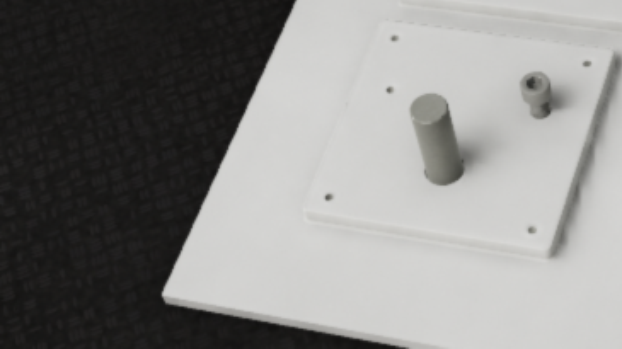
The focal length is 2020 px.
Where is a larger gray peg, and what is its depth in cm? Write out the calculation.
Pixel: (431, 131)
Endpoints: (417, 144), (454, 134)
Size in the image = √((454 - 417)² + (144 - 134)²) = 38 px
Physical size ≈ 1.6 cm
Distance = focal length · physical size / size in the image = 2020 · 1.6 / 38 = 85.1 cm
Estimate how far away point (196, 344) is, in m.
0.84
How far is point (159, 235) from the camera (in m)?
0.88
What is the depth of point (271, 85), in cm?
92.1
